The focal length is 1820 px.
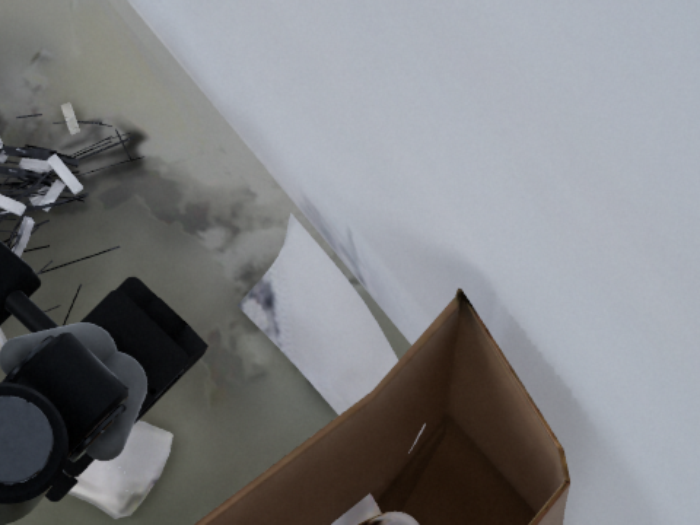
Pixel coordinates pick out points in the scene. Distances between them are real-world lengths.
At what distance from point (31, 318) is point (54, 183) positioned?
11.8 centimetres

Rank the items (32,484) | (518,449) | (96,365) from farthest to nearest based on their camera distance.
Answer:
1. (518,449)
2. (96,365)
3. (32,484)

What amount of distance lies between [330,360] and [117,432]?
0.822 feet

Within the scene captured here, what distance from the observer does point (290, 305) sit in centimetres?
122.3

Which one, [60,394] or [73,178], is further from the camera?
[73,178]

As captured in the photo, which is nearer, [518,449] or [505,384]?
[505,384]

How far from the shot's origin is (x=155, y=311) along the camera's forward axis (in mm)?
1137

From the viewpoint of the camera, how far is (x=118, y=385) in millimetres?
991

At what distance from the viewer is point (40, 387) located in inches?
38.23

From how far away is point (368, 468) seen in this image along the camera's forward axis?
3.611 ft

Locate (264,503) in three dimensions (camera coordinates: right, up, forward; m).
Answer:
(-0.047, -0.132, 0.994)

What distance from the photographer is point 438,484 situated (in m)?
1.203

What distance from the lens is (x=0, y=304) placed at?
3.558 feet

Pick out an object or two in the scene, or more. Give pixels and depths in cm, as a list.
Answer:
- white paper sheet (309, 320): 121.7 cm

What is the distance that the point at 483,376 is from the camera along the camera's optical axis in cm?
105.5

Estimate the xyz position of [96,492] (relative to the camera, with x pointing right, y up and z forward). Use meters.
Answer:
(-0.164, -0.149, 1.183)

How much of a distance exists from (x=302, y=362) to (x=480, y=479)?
0.142 meters

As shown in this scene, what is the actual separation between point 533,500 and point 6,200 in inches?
15.16
